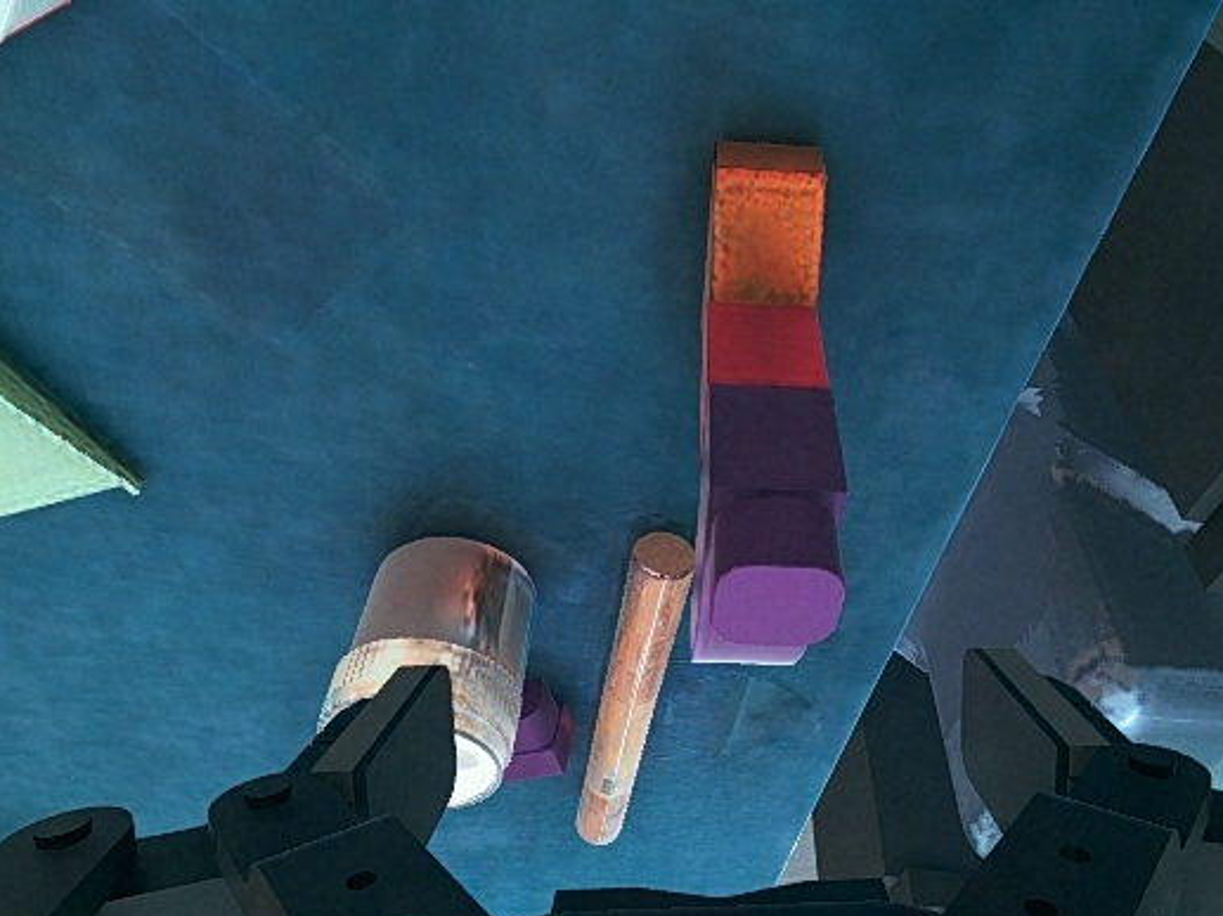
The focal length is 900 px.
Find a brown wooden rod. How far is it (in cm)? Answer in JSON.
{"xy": [642, 668], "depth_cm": 39.9}
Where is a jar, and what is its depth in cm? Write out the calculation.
Location: (474, 585)
Edges: (371, 585), (531, 625)
Span in the image = √((531 - 371)² + (625 - 585)²) = 165 px
Physical span ≈ 6.7 cm
Distance = focal length · physical span / span in the image = 900 · 6.7 / 165 = 36.5 cm
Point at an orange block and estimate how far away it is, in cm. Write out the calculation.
Location: (751, 221)
Edges: (707, 240), (820, 249)
Span in the image = √((820 - 707)² + (249 - 240)²) = 113 px
Physical span ≈ 3.2 cm
Distance = focal length · physical span / span in the image = 900 · 3.2 / 113 = 25.5 cm
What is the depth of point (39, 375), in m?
0.319
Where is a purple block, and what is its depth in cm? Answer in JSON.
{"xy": [762, 552], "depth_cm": 19.0}
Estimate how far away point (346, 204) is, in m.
0.276
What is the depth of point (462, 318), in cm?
30.4
